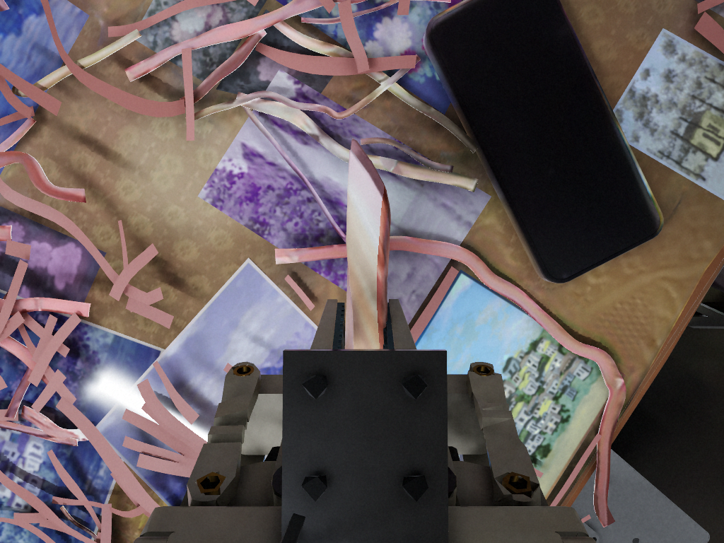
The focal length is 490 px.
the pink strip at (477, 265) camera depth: 313 mm
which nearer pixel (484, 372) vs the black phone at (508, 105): pixel (484, 372)
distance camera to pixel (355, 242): 190 mm
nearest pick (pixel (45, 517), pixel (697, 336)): pixel (45, 517)
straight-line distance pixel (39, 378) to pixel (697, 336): 1225 mm
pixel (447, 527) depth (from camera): 80 mm
